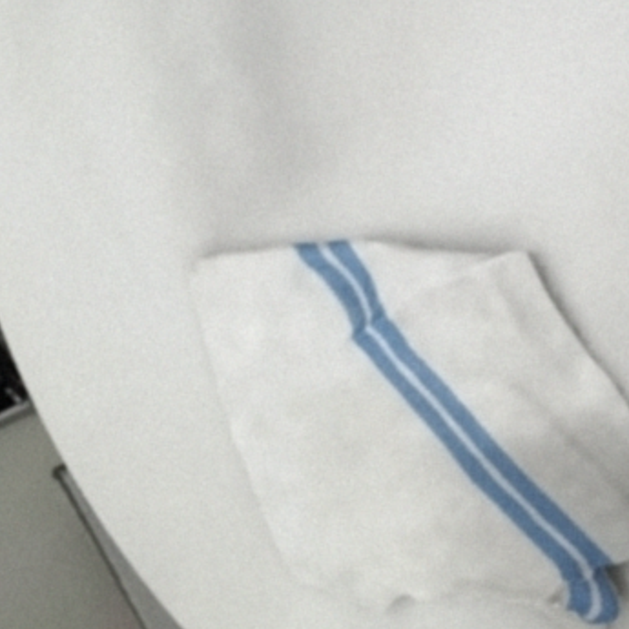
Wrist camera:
closer one (the white cloth at (400, 482), pixel (247, 542)) = white cloth at (400, 482)
distance camera to pixel (628, 174) (cm) = 15
depth of pixel (288, 95) (cm) = 21
pixel (159, 407) camera range (cm) = 39
